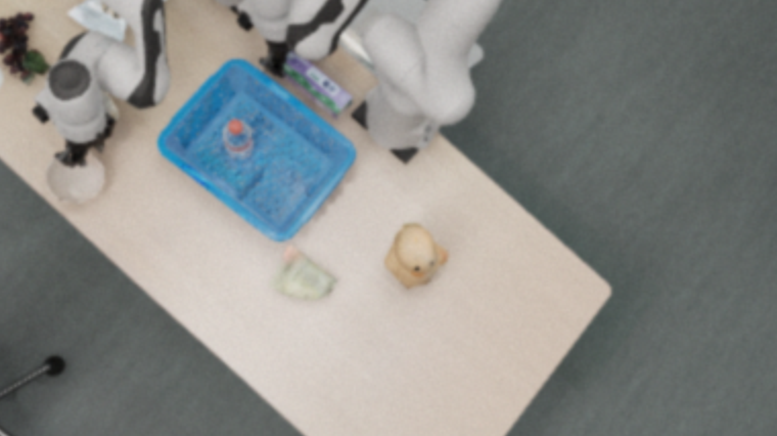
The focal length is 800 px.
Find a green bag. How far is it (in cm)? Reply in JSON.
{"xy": [297, 285], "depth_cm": 174.0}
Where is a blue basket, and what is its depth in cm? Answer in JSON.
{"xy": [250, 213], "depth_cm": 167.5}
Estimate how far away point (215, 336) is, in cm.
171.1
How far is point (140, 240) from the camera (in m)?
1.730
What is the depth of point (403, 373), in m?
1.756
